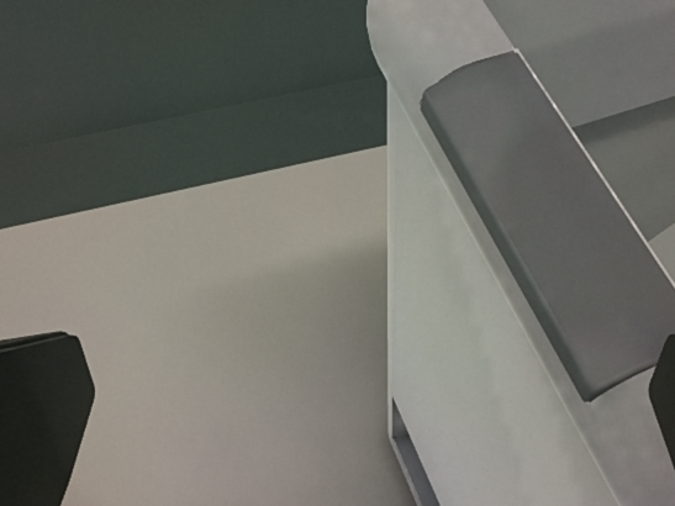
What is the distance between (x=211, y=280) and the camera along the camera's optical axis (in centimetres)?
54.4

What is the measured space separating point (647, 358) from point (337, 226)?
17.03 inches

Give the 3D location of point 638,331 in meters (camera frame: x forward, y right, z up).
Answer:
(0.142, 0.054, -0.014)

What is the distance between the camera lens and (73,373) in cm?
10.0

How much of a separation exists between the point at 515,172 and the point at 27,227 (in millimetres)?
475

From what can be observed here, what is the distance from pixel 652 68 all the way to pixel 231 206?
0.35m

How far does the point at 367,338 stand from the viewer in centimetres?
52.3

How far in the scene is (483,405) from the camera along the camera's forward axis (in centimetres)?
23.3

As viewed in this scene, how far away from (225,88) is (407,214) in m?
1.45

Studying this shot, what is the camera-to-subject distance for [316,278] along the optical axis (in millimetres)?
546

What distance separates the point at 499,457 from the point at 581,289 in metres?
0.10

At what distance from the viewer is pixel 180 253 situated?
0.56 m

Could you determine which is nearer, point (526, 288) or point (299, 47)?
point (526, 288)

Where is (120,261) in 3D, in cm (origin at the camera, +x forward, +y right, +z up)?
(55.2, -14.8, -0.5)

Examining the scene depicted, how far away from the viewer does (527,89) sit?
17.1 cm

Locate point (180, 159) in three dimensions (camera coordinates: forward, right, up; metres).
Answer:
(1.536, -0.297, 0.177)

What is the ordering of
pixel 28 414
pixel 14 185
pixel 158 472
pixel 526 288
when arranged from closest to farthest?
pixel 28 414 < pixel 526 288 < pixel 158 472 < pixel 14 185

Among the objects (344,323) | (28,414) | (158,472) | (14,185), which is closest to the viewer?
(28,414)

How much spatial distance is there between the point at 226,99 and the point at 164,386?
1183mm

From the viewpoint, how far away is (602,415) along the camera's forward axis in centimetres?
14.2

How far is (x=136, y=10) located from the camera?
5.716 feet

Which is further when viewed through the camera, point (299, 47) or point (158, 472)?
point (299, 47)

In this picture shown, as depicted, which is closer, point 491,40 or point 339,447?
point 491,40
